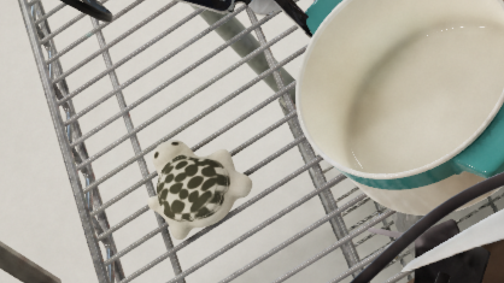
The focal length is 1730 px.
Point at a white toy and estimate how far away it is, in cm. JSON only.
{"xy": [203, 196], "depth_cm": 102.6}
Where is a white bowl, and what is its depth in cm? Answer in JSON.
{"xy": [382, 100], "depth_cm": 96.9}
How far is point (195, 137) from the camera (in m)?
2.068
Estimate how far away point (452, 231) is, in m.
0.692
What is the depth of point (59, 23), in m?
2.295
